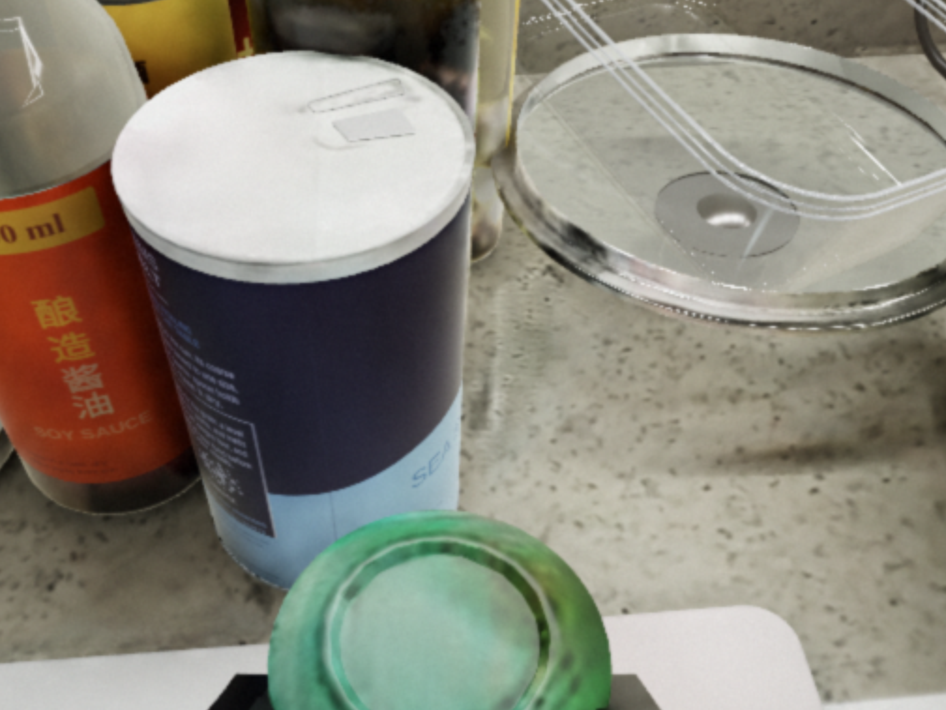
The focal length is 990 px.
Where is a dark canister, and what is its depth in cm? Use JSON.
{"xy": [334, 212], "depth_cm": 22.2}
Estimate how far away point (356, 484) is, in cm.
27.4
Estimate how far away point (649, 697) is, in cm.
11.5
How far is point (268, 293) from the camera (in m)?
0.218
